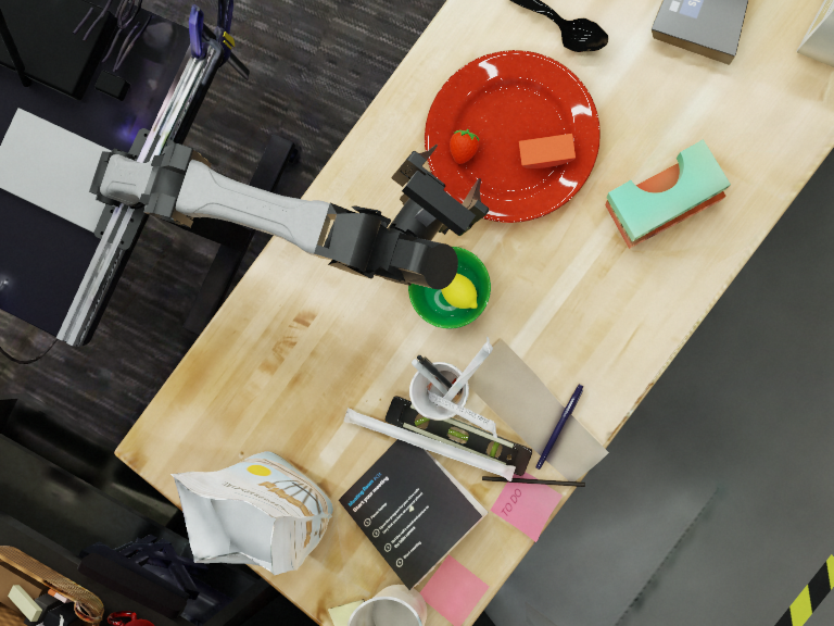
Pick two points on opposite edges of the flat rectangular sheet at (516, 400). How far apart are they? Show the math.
Physical size: about 8.1 cm
Opposite edges: (500, 417), (539, 378)
Apparent size = sqrt((539 - 500)^2 + (417 - 378)^2) = 55 px
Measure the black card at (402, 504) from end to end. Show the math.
Physical size: about 17.5 cm
Opposite edges: (367, 469), (449, 552)
Apparent size = sqrt((449 - 367)^2 + (552 - 469)^2) = 117 px
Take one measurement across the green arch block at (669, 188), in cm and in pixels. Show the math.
Physical size: about 15.3 cm
Opposite edges: (618, 218), (717, 162)
Apparent size = sqrt((717 - 618)^2 + (218 - 162)^2) = 114 px
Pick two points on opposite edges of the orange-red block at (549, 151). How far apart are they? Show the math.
Physical size: about 7.8 cm
Opposite edges: (520, 156), (574, 148)
Apparent size = sqrt((574 - 520)^2 + (156 - 148)^2) = 55 px
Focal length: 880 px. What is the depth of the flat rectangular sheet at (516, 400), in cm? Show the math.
Distance = focal length * physical size / apparent size = 880 * 8.1 / 55 = 129.6 cm
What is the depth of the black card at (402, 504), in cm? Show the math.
Distance = focal length * physical size / apparent size = 880 * 17.5 / 117 = 131.6 cm
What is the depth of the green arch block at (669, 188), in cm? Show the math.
Distance = focal length * physical size / apparent size = 880 * 15.3 / 114 = 118.1 cm
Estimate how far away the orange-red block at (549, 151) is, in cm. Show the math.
Distance = focal length * physical size / apparent size = 880 * 7.8 / 55 = 124.8 cm
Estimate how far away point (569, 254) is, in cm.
129.6
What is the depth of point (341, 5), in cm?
238.0
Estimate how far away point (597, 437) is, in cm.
127.4
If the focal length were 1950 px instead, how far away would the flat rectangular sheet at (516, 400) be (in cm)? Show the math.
Distance = focal length * physical size / apparent size = 1950 * 8.1 / 55 = 287.2 cm
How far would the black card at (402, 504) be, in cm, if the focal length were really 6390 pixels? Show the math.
Distance = focal length * physical size / apparent size = 6390 * 17.5 / 117 = 955.8 cm
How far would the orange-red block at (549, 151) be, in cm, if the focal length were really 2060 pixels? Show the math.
Distance = focal length * physical size / apparent size = 2060 * 7.8 / 55 = 292.1 cm
